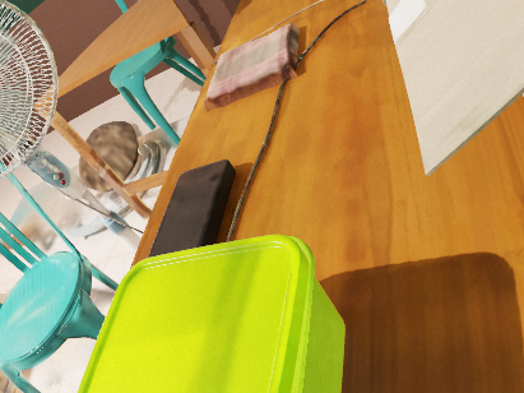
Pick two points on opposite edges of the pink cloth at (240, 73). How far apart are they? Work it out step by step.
Actual size ~ 15.7 cm
Edges: (207, 89), (298, 47)
Apparent size = sqrt((298 - 207)**2 + (89 - 47)**2) = 100 px
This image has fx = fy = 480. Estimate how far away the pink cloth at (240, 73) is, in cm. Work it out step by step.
Distance from the camera = focal length * actual size / apparent size = 480 * 15.7 / 100 = 75.4 cm
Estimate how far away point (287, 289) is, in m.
0.275
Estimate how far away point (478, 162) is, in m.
0.381
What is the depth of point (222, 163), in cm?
56.1
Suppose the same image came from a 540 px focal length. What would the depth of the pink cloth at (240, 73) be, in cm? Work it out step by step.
Distance from the camera = focal length * actual size / apparent size = 540 * 15.7 / 100 = 84.8 cm
